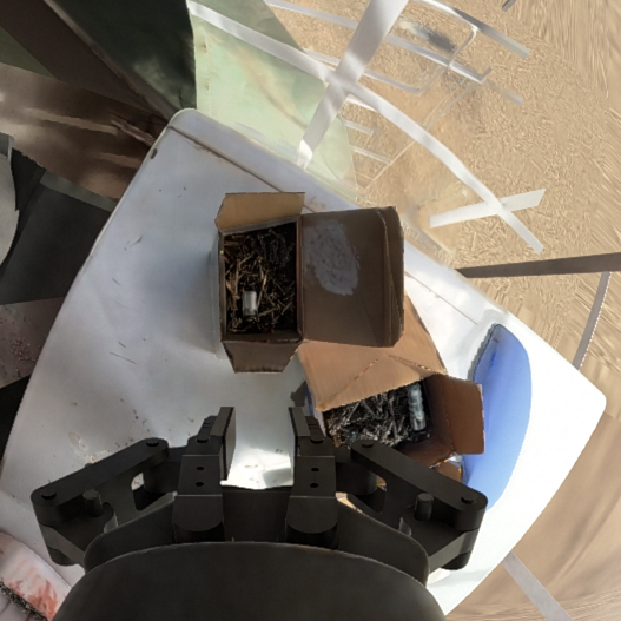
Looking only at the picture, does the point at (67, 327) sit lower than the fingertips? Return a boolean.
false

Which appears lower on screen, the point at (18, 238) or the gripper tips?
the gripper tips

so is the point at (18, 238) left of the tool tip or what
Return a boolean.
true

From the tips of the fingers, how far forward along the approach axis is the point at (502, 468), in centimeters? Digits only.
13.4

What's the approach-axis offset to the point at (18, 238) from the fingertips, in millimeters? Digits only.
140

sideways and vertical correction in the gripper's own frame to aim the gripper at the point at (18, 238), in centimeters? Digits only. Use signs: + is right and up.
[-24.6, 11.0]

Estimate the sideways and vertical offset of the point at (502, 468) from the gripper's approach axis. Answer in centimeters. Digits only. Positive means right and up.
[25.9, -13.6]

